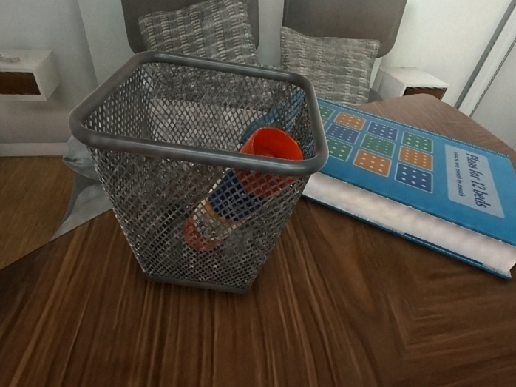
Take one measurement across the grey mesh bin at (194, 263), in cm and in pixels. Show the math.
Actual span ~ 13.3 cm
Edges: (175, 284), (210, 58)
Span in pixels = sqrt((210 - 175)**2 + (284 - 58)**2) = 229 px
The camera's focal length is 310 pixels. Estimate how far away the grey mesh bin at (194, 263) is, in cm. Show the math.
Depth = focal length * actual span / span in pixels = 310 * 13.3 / 229 = 18.0 cm
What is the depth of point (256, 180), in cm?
11.7
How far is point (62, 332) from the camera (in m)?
0.164
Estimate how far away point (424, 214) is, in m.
0.238
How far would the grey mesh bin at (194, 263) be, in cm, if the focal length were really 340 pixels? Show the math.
Depth = focal length * actual span / span in pixels = 340 * 13.3 / 229 = 19.7 cm
